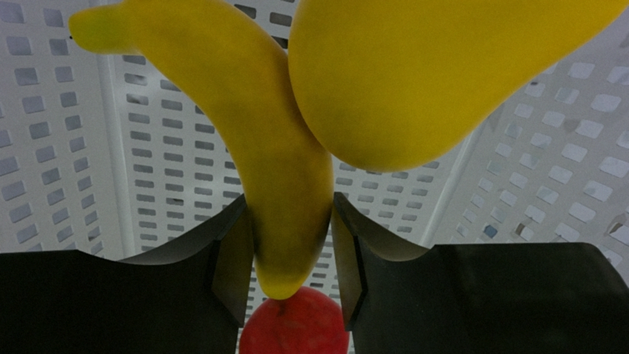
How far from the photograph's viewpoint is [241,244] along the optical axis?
11.1 centimetres

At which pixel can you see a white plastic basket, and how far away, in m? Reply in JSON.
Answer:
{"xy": [115, 216], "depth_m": 0.160}

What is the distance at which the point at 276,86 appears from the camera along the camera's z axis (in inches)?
3.78

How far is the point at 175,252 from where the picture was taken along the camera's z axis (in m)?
0.073

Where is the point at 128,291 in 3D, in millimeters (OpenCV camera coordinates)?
(-30, 18, 45)

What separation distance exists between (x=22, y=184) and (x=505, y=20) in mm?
236

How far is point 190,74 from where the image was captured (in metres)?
0.092

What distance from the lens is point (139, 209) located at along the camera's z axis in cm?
17.4

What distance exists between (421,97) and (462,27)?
0.017 meters

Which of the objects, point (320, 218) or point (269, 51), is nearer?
point (269, 51)

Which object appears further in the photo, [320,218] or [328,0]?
[320,218]

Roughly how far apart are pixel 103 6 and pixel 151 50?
0.031 meters

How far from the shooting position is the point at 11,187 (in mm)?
162

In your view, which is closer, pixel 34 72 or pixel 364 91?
pixel 364 91

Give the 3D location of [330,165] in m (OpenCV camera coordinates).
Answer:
(0.007, -0.005, 0.122)

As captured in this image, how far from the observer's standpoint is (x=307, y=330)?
15.3 cm

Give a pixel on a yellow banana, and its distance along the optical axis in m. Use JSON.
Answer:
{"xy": [252, 92], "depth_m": 0.094}

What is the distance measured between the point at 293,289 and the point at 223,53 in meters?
0.116

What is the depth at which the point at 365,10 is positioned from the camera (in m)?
0.065
